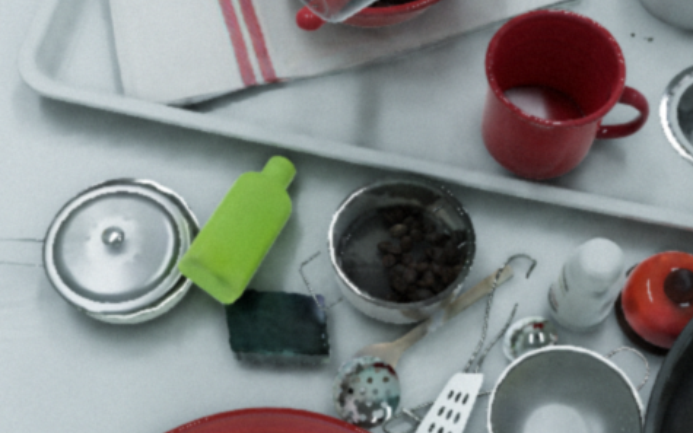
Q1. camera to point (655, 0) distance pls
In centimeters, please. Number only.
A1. 79.5

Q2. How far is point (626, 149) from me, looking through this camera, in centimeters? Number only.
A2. 75.7

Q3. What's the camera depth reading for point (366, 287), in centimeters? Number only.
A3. 71.3

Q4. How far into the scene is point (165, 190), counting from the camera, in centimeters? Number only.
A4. 71.6

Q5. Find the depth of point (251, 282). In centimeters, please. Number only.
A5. 71.6

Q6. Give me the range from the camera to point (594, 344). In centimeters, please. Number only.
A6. 69.7

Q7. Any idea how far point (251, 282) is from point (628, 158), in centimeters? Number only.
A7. 27.9

